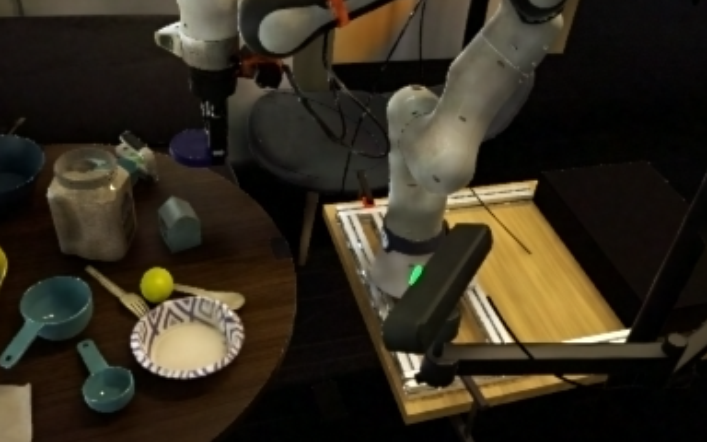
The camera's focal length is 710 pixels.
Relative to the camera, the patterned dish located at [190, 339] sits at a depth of 1.03 meters.
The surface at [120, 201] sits 1.10 meters from the camera.
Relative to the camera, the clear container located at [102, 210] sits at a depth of 1.07 meters.
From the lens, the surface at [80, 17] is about 2.45 meters away.
